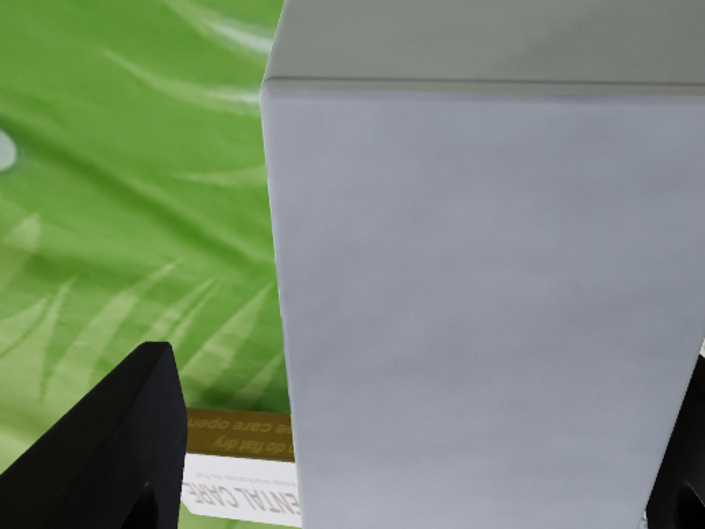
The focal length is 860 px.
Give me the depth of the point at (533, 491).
The depth at the point at (533, 491) is 79 millimetres.

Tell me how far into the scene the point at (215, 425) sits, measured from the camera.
Seen from the camera, the point at (215, 425) lies at a depth of 209 millimetres.

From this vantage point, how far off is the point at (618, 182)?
The point at (618, 182) sits 57 millimetres from the camera.

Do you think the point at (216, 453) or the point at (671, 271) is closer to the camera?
Weighing the point at (216, 453) against the point at (671, 271) for camera distance, the nearer is the point at (671, 271).

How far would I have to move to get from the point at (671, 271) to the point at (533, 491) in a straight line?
From the point at (671, 271) to the point at (533, 491) it is 28 millimetres.

